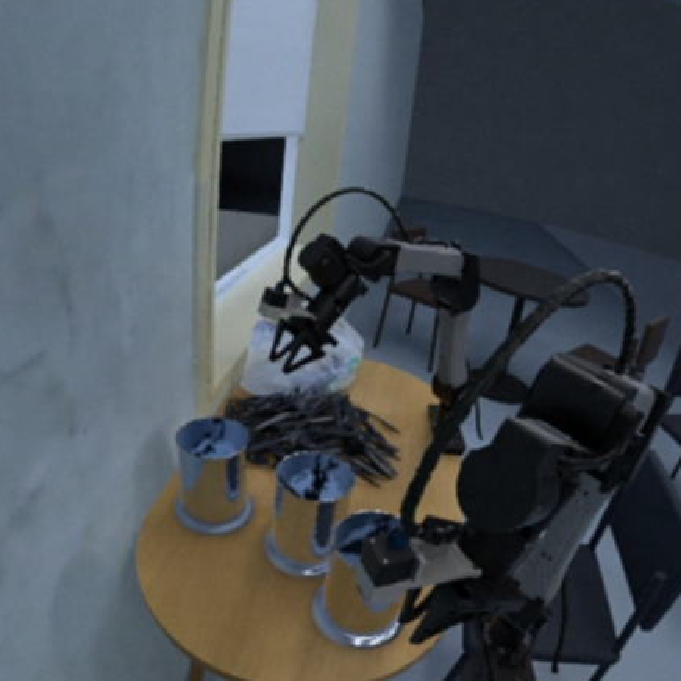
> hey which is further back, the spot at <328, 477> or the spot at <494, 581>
the spot at <328, 477>
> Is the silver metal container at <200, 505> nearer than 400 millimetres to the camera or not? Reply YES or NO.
NO
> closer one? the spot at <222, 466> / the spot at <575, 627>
the spot at <222, 466>
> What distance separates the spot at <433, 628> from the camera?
401 millimetres
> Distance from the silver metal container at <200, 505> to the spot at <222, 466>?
99 millimetres
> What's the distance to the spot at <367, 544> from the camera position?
343 millimetres
